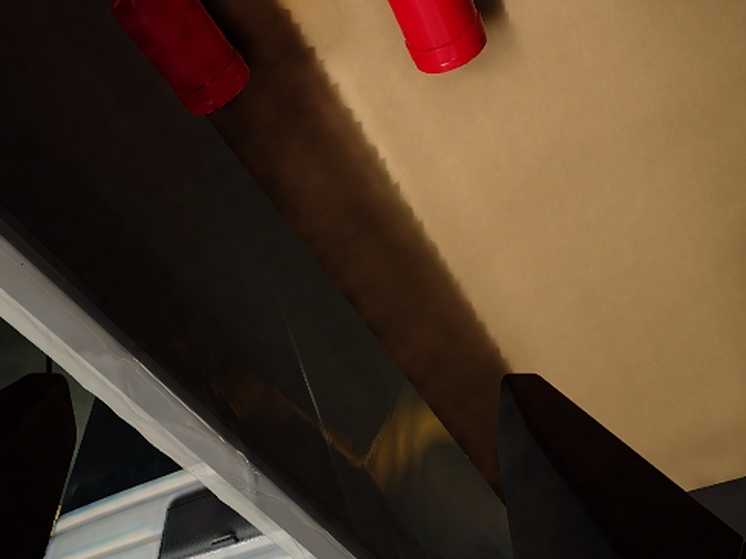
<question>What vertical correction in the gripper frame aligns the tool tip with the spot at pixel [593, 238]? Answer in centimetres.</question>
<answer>8.5 centimeters down.</answer>
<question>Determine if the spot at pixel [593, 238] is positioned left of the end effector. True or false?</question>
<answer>False.</answer>
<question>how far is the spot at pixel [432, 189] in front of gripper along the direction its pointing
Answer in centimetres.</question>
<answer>About 22.8 centimeters.</answer>
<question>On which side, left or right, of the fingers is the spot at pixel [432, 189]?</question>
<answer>Right.</answer>
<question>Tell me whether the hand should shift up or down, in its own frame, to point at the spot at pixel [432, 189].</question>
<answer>Down.</answer>
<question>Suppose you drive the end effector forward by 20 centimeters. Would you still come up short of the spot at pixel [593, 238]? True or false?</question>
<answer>True.</answer>
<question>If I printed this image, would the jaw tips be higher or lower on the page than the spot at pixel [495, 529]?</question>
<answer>Higher.</answer>
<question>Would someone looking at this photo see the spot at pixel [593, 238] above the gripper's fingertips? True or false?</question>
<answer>True.</answer>
